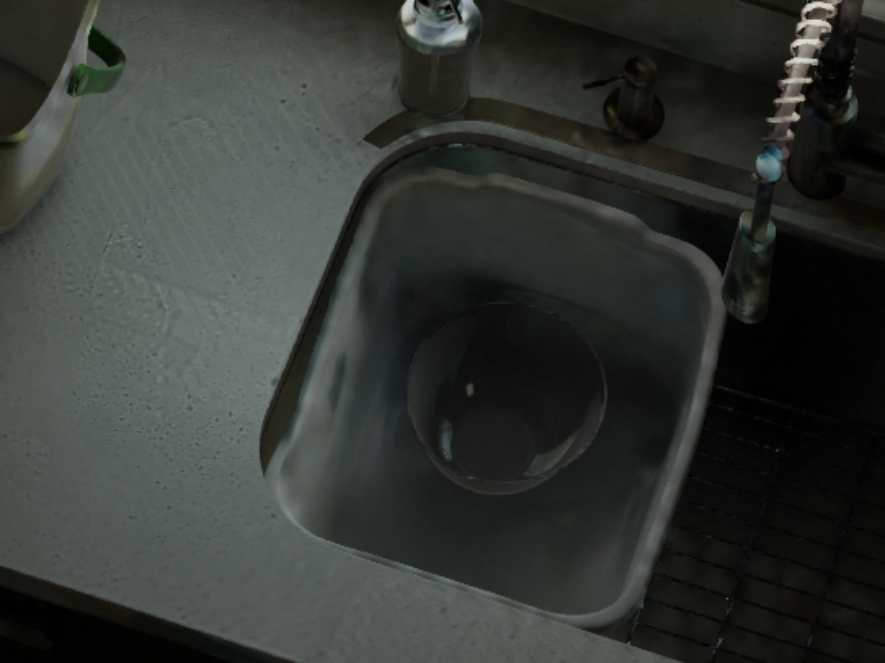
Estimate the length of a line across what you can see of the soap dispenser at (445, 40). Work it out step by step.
Actual size: about 6.6 cm
Opposite edges: (397, 40), (479, 40)
Apparent size = 479 - 397 = 82 px
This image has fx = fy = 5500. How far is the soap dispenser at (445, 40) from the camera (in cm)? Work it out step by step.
Depth = focal length * actual size / apparent size = 5500 * 6.6 / 82 = 442.7 cm
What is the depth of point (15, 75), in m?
4.488
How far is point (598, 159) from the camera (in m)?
4.478
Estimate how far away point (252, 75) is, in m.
4.505
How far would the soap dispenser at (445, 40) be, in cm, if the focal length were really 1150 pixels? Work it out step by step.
Depth = focal length * actual size / apparent size = 1150 * 6.6 / 82 = 92.6 cm
